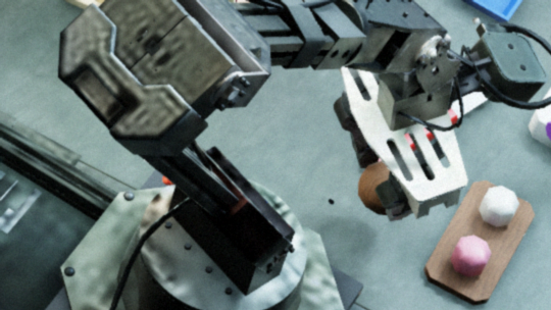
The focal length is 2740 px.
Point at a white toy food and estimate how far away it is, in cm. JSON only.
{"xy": [500, 215], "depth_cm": 215.8}
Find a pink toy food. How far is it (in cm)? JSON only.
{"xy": [470, 249], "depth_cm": 212.8}
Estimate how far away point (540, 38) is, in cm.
206.2
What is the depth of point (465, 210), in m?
2.179
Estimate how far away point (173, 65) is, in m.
1.645
